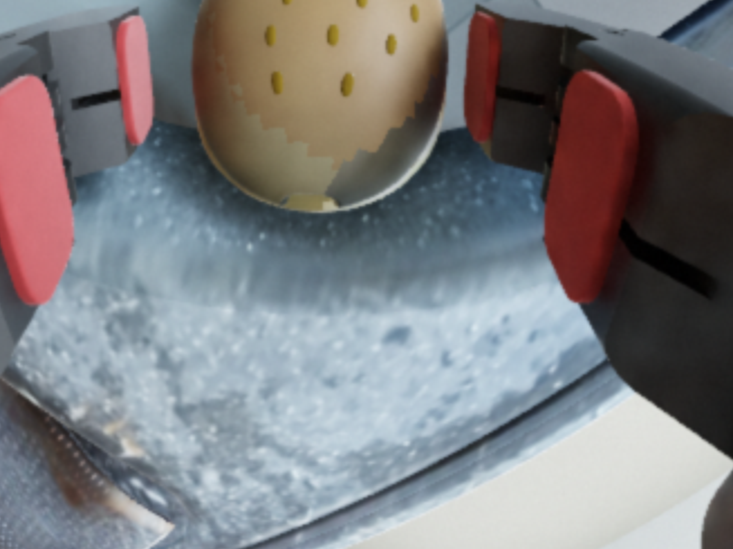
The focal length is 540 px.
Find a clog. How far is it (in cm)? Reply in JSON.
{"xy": [274, 72], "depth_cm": 13.8}
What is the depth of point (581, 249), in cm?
7.5
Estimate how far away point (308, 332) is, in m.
0.162
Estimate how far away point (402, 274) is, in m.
0.156
